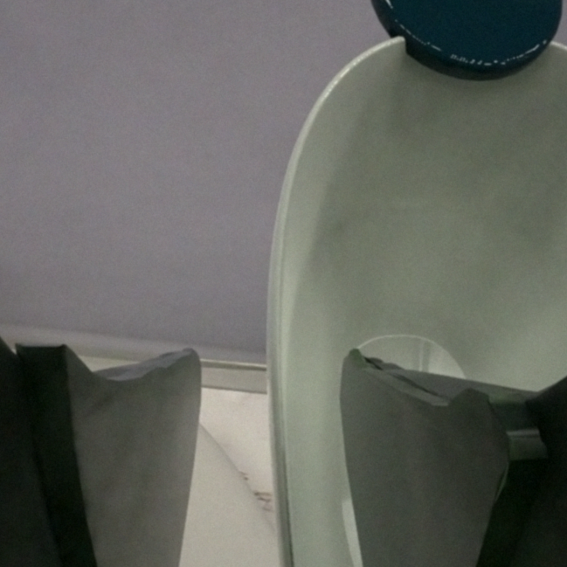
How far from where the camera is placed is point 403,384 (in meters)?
0.084

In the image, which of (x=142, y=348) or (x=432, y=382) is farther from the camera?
(x=142, y=348)

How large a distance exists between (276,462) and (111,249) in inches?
15.39

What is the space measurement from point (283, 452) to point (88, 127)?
36.0cm

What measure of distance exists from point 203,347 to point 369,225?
0.366 metres

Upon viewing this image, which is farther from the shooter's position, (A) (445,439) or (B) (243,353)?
(B) (243,353)

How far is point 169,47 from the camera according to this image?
1.281ft

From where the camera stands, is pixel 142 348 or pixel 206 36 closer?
pixel 206 36

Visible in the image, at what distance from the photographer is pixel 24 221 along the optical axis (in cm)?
46.4

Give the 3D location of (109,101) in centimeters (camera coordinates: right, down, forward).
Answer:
(-10.4, -10.9, 41.1)

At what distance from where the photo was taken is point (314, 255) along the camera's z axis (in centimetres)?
16.5

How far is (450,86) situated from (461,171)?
2.7 centimetres

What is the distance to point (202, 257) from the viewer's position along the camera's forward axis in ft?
1.561

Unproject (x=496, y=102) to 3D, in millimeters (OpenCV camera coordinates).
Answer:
(46, -39, 149)

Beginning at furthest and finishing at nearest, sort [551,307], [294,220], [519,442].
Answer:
[551,307], [294,220], [519,442]

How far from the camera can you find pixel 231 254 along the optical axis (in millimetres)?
474

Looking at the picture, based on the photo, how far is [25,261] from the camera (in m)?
0.483

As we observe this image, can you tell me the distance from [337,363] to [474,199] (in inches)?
2.13

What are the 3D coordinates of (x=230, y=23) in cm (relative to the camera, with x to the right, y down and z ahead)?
(-2.9, -14.4, 38.1)

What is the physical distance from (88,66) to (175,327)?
7.81 inches

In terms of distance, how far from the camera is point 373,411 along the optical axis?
0.096 metres

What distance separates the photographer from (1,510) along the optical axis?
0.041 m

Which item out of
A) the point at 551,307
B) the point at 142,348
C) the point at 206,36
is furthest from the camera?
the point at 142,348
